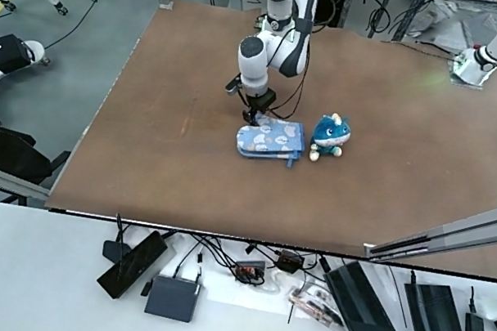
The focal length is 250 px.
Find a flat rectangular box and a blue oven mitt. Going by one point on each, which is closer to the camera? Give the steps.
Flat rectangular box: pixel (181, 292), depth ~ 80.1 cm
Blue oven mitt: pixel (250, 138), depth ~ 99.5 cm
Comparison: 80.1 < 99.5
Closer: flat rectangular box
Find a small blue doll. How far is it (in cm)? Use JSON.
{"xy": [336, 131], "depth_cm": 91.2}
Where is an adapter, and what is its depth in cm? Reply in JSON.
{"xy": [476, 323], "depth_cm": 83.9}
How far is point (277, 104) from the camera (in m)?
1.152
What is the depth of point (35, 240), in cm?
85.7
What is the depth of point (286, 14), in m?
1.134
